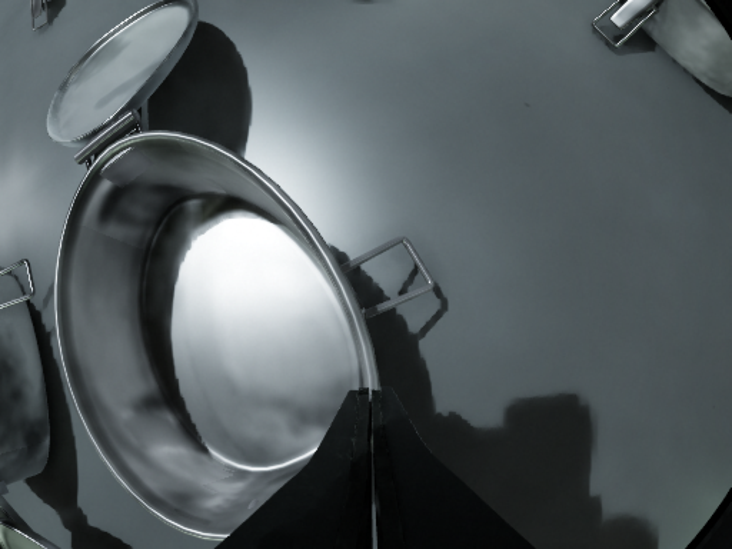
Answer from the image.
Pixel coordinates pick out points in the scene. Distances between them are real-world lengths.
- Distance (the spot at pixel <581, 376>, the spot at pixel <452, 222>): 10.3 cm.
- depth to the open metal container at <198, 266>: 17.6 cm.
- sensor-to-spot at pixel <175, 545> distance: 16.2 cm.
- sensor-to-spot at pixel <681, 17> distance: 15.6 cm.
